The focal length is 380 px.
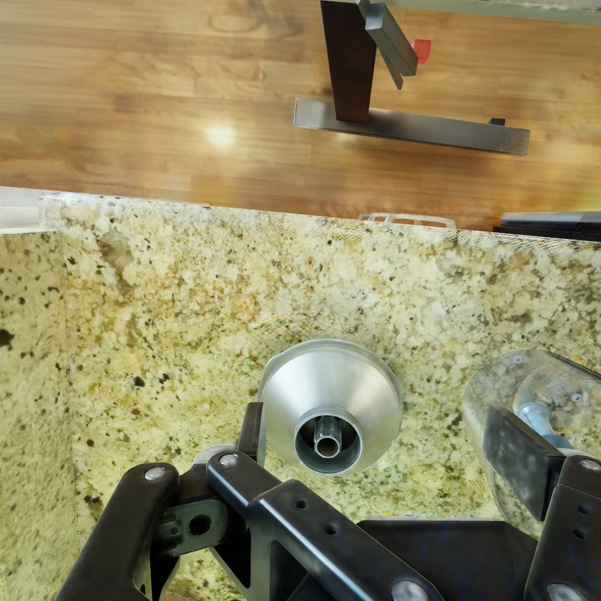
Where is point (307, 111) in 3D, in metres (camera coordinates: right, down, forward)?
(0.021, -0.535, 1.087)

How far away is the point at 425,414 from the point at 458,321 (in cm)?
9.9

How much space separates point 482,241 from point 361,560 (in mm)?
329

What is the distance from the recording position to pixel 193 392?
400 millimetres

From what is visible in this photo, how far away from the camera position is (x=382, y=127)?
1.08 meters

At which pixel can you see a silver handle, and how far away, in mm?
(439, 219), 438 mm

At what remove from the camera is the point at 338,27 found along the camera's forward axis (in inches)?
24.70

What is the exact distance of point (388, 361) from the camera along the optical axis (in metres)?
0.37

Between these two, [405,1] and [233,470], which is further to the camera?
[405,1]

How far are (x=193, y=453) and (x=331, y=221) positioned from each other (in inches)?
11.26

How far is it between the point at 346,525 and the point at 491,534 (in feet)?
0.11

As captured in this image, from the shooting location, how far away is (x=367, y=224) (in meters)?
0.35

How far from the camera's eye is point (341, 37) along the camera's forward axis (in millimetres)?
657

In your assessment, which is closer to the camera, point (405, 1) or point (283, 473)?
point (405, 1)

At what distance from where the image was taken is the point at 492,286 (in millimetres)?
350

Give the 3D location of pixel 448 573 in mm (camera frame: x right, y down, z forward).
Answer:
(28, 52, 73)

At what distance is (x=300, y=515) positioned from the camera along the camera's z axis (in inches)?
3.07
